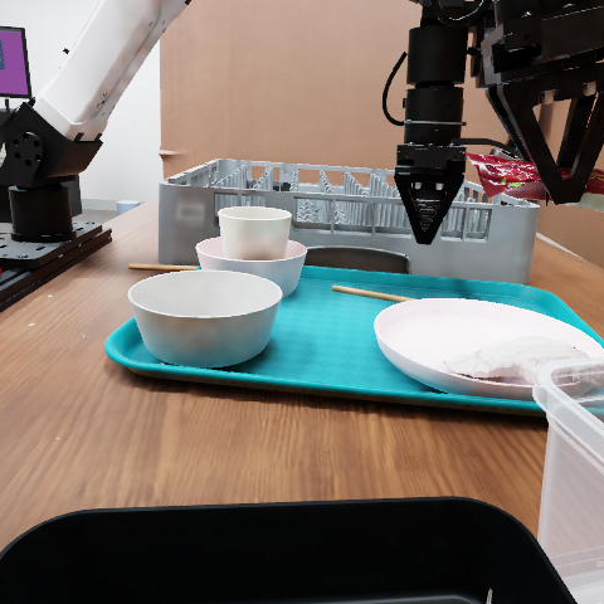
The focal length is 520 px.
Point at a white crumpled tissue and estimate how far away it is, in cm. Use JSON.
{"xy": [524, 355], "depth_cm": 39.8}
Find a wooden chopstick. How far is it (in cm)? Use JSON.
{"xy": [386, 297], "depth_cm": 57.5}
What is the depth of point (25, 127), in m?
0.55
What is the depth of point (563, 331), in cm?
47.2
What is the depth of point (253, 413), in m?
0.35
